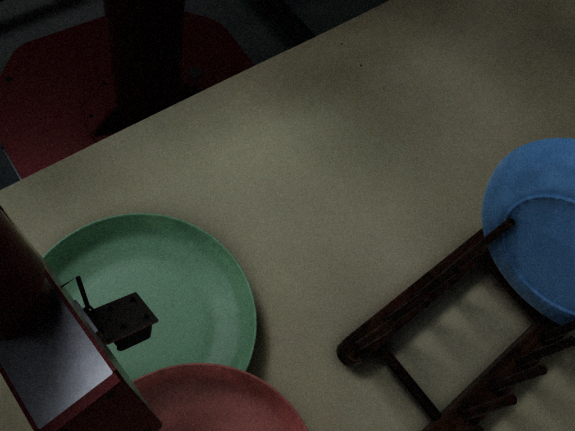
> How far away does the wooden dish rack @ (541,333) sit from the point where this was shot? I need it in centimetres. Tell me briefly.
About 55.5cm from the camera.
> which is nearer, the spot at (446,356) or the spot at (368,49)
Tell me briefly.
The spot at (446,356).
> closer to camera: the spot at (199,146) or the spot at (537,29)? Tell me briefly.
Looks like the spot at (199,146).
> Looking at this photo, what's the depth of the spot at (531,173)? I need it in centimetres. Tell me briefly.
About 47.7cm from the camera.
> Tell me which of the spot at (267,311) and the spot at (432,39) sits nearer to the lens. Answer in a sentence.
The spot at (267,311) is nearer the lens.
